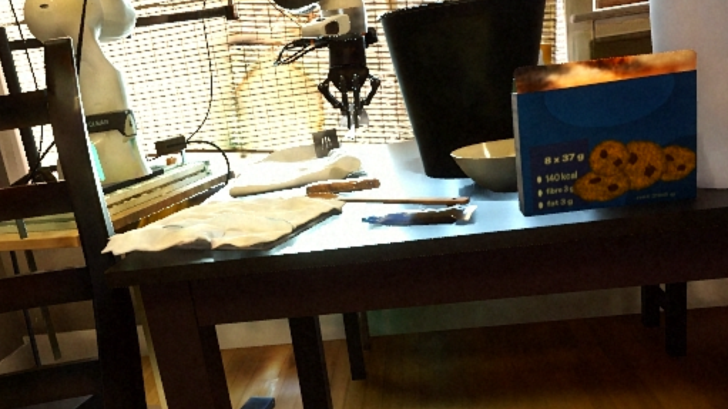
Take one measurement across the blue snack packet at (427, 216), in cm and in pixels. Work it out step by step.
Real span ~ 13.2 cm
Edges: (367, 222), (472, 213)
Span in the image = sqrt((472 - 367)**2 + (222 - 213)**2) = 105 px
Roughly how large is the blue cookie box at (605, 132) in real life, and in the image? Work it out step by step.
Real span ~ 19.9 cm
Edges: (514, 142), (696, 124)
Span in the image = sqrt((696 - 514)**2 + (142 - 124)**2) = 183 px
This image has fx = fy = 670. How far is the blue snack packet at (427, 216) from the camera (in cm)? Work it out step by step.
Depth = focal length * real span / span in the image = 670 * 13.2 / 105 = 84.2 cm
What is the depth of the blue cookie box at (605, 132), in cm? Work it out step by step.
Depth = focal length * real span / span in the image = 670 * 19.9 / 183 = 72.9 cm
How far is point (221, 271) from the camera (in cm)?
81.5
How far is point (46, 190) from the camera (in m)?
0.977
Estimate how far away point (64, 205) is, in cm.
98.3
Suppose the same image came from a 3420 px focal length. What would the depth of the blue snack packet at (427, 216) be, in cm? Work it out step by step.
Depth = focal length * real span / span in the image = 3420 * 13.2 / 105 = 429.9 cm
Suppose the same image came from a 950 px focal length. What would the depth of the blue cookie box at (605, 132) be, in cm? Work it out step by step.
Depth = focal length * real span / span in the image = 950 * 19.9 / 183 = 103.3 cm
